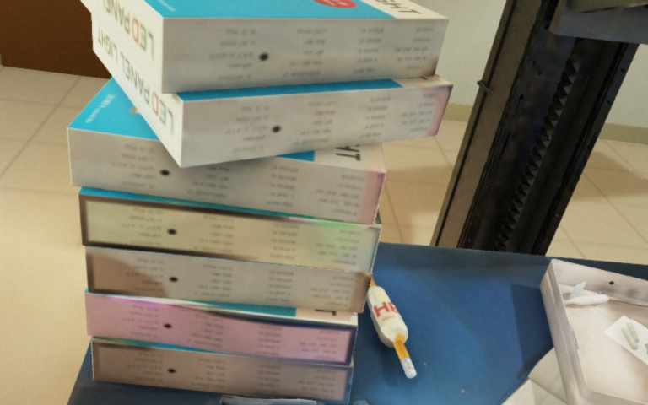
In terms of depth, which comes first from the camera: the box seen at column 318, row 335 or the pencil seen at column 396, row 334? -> Pretty sure it's the box.
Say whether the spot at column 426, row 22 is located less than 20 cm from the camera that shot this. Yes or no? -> no
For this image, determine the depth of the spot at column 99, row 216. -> It's about 33.4 cm away.
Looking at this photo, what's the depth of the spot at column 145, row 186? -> Depth: 33.1 cm.
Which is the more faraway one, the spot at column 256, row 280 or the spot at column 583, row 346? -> The spot at column 583, row 346 is farther.
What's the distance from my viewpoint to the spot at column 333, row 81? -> Its depth is about 32.6 cm.
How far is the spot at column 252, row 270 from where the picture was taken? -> It's about 36.1 cm away.
